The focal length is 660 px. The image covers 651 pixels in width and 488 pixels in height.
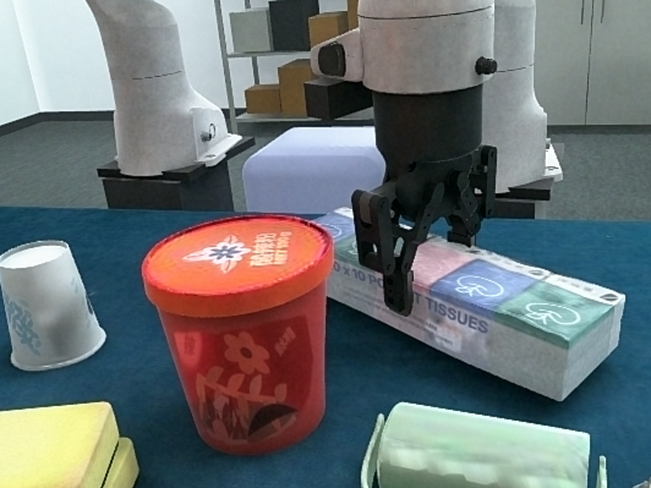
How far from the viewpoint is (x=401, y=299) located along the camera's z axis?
488 mm

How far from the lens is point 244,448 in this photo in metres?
0.411

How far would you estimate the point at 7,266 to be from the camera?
513mm

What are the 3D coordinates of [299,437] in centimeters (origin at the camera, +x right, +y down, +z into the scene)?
(-1.7, 12.2, 42.0)

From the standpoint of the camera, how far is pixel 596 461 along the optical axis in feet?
1.261

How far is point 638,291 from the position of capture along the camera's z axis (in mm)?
559

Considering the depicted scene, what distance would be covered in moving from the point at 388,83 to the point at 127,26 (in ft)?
2.021

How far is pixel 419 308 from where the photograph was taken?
0.488m

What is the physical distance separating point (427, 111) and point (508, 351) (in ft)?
0.539

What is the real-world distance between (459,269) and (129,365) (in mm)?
266

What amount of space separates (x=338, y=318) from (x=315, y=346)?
0.155 m

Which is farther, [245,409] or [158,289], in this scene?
[245,409]

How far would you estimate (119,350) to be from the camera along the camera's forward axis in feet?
1.779

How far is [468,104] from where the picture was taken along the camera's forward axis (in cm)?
43.0

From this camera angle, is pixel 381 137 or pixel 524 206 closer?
pixel 381 137

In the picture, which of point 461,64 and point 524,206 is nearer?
point 461,64

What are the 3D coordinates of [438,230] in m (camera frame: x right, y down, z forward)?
(0.122, -0.015, 0.716)
